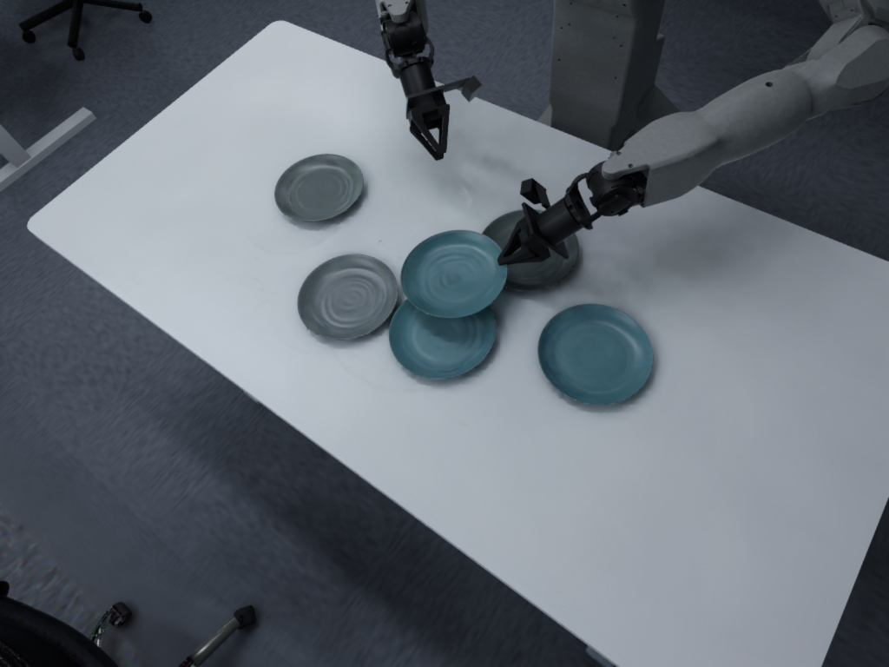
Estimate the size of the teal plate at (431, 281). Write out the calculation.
Actual span ≈ 18.4 cm
Opposite edges: (400, 274), (506, 274)
Apparent span = 506 - 400 = 106 px
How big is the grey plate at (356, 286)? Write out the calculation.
Actual span ≈ 18.4 cm
Opposite edges: (298, 313), (396, 280)
Apparent span = sqrt((396 - 298)^2 + (313 - 280)^2) = 103 px
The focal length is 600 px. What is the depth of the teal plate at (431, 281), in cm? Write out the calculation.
Distance from the camera = focal length * actual span / apparent span = 600 * 18.4 / 106 = 104.2 cm
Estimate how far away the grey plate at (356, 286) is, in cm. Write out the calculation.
Distance from the camera = focal length * actual span / apparent span = 600 * 18.4 / 103 = 107.2 cm
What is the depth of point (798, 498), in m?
0.849
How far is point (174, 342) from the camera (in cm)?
200.4
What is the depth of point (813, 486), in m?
0.854
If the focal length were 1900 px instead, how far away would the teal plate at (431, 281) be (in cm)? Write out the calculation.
Distance from the camera = focal length * actual span / apparent span = 1900 * 18.4 / 106 = 329.8 cm
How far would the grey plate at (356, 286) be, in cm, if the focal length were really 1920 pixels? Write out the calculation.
Distance from the camera = focal length * actual span / apparent span = 1920 * 18.4 / 103 = 343.0 cm
